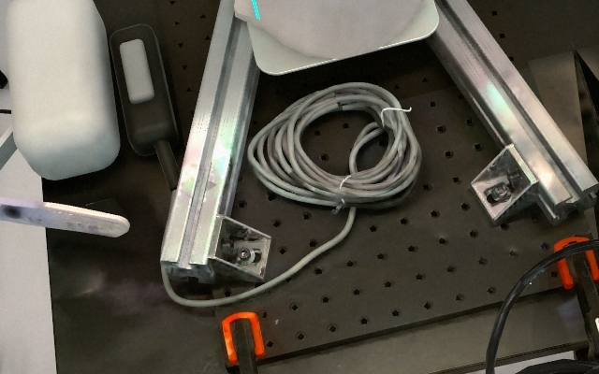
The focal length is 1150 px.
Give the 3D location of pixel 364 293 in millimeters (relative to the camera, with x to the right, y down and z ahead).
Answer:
(52, 84, 908)

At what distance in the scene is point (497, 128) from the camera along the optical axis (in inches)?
36.44

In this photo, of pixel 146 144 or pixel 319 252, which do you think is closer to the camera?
pixel 319 252

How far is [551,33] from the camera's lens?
1.013 metres

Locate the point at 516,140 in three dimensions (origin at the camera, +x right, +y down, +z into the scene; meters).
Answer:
(0.171, -0.037, 0.907)

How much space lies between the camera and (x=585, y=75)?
98.5 centimetres

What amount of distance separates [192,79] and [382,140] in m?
0.185

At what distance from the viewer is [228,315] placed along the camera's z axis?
3.003 feet

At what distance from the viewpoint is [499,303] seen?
0.892 metres

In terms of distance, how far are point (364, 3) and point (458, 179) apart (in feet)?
0.540

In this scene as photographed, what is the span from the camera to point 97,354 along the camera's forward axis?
3.049 ft

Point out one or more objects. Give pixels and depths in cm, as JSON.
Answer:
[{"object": "white rounded box", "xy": [44, 68], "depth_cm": 97.2}, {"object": "coiled grey cable", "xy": [367, 191], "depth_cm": 91.7}, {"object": "enabling switch", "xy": [138, 59], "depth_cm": 100.9}]

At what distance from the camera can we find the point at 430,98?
984mm

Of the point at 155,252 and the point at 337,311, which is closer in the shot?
the point at 337,311

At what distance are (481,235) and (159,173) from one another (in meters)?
0.285

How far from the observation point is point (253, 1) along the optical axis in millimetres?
966

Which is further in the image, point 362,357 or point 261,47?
point 261,47

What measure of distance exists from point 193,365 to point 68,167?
0.205 meters
